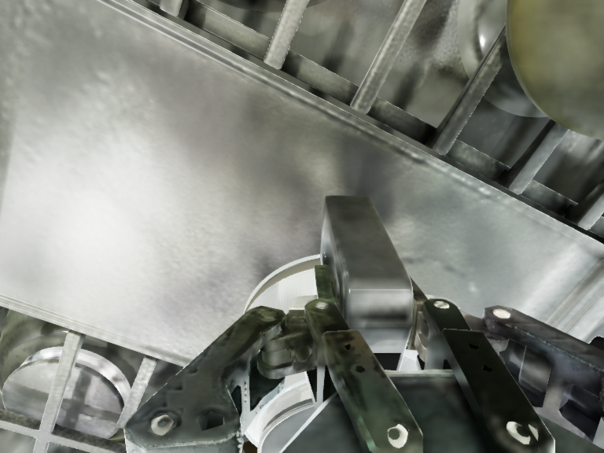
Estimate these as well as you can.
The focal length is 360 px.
depth at the spot at (239, 270): 10.1in.
distance camera to the stove grate at (377, 74): 8.1in.
the spot at (329, 341) to the stove grate at (377, 74) straight line: 6.5in.
camera range gap the spot at (176, 179) over the spot at (329, 341): 5.3in.
d(the spot at (239, 270), the spot at (506, 179)): 7.6in.
camera distance the spot at (460, 277) minus the spot at (274, 123): 1.8in.
